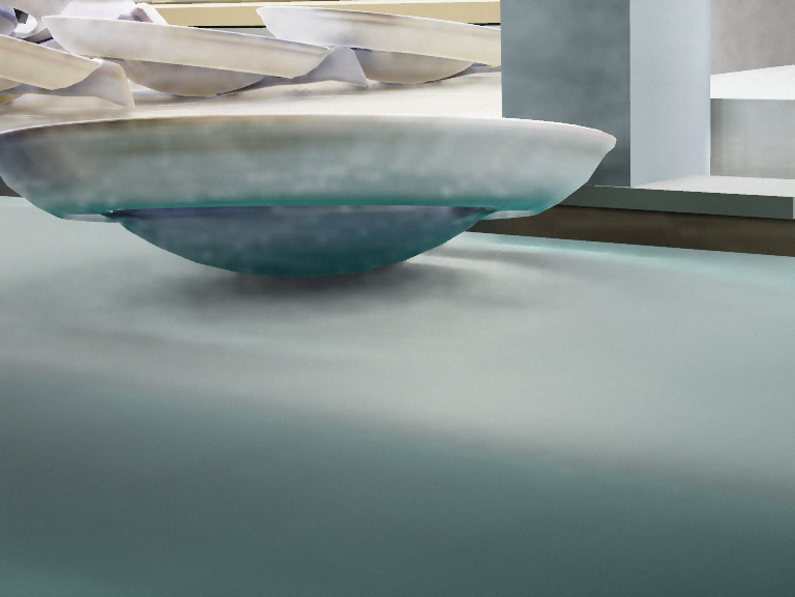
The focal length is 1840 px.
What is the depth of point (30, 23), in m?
0.97
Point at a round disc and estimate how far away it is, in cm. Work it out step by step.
Location: (303, 194)
Edge pixels: (20, 194), (569, 194)
Size in pixels = 569 - 20 = 549 px
Real size ≈ 11.2 cm
Distance = focal length * real size / size in pixels = 1840 * 11.2 / 549 = 37.5 cm
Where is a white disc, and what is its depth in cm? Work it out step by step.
Location: (248, 59)
Edge pixels: (63, 46), (368, 82)
Size in pixels = sqrt((368 - 63)^2 + (82 - 46)^2) = 307 px
Real size ≈ 14.0 cm
Distance = focal length * real size / size in pixels = 1840 * 14.0 / 307 = 83.9 cm
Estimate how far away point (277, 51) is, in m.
0.81
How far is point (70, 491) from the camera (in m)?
0.24
